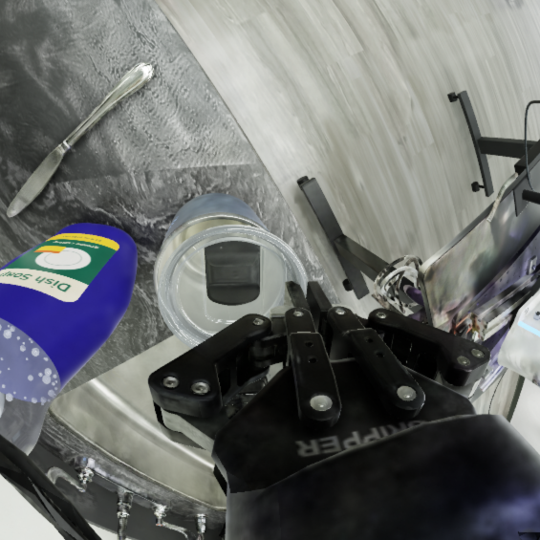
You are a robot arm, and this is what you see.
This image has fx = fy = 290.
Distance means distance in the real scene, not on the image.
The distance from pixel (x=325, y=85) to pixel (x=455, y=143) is 0.814 m.
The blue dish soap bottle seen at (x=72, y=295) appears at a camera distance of 0.135 m.
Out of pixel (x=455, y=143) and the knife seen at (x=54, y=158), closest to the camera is the knife seen at (x=54, y=158).
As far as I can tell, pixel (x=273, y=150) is 1.078 m from the camera.
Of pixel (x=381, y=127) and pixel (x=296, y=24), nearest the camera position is pixel (x=296, y=24).
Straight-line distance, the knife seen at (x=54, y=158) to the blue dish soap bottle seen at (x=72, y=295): 0.171 m.
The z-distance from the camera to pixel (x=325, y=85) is 1.009 m.
